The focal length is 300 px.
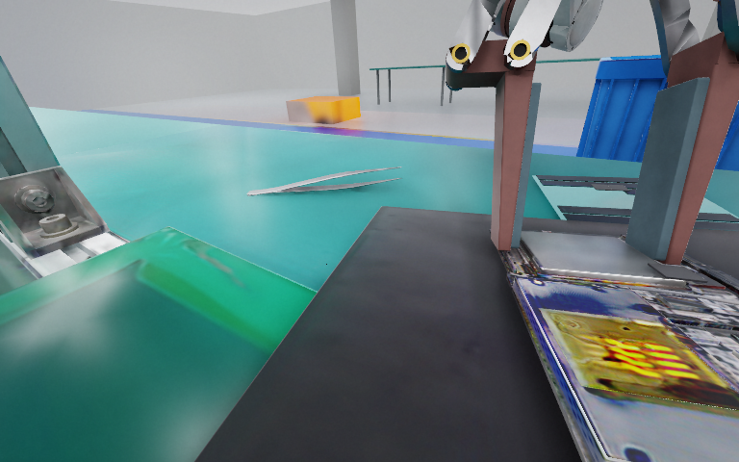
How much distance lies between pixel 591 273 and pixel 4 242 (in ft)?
1.038

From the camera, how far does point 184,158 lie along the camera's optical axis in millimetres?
361

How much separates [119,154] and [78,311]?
1.282 ft

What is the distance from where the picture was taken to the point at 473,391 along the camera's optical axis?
0.063 metres

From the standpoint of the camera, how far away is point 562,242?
12.4 centimetres

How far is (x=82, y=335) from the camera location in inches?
3.68

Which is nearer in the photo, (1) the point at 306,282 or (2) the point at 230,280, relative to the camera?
(2) the point at 230,280

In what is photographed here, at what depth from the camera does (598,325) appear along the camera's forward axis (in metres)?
0.070

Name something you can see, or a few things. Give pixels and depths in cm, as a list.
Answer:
- silver tweezers (283, 189): 24.0 cm

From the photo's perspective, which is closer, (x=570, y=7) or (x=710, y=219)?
(x=710, y=219)

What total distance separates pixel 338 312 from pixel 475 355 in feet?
0.122

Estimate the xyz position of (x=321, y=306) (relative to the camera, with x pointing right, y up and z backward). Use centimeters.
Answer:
(-1.4, -2.2, -8.8)

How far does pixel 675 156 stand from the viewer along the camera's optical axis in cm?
10.1

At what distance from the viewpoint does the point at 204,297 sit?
0.107m

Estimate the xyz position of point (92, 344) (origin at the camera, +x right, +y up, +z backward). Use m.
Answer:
(-0.082, -0.034, -0.090)

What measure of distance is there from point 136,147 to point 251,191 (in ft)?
1.004

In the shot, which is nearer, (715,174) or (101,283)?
(101,283)

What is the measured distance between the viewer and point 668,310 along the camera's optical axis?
82mm
